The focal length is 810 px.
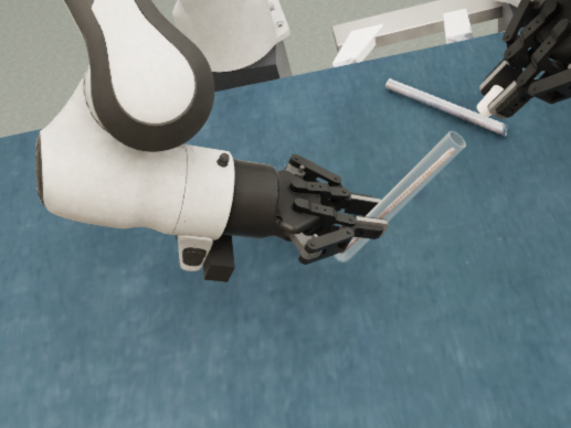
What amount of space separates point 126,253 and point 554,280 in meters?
0.52

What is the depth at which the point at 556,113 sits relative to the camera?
103.9 centimetres

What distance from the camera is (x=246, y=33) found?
1.20m

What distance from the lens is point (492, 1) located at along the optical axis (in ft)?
4.17

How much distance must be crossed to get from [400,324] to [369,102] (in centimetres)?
36.3

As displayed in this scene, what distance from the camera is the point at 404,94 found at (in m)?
1.11

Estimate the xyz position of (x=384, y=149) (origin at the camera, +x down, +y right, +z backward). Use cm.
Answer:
(-8.5, 13.1, -106.0)

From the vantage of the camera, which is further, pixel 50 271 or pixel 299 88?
pixel 299 88

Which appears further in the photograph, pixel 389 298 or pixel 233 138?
pixel 233 138

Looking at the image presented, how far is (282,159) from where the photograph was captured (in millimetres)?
1087

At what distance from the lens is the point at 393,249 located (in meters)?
0.96

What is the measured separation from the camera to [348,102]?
113.2 centimetres

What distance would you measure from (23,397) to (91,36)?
48.6cm

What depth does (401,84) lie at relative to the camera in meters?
1.11

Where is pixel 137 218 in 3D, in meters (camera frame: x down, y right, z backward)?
(0.004, -0.135, -0.739)

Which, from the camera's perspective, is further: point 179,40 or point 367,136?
point 367,136

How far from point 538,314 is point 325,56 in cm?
160.8
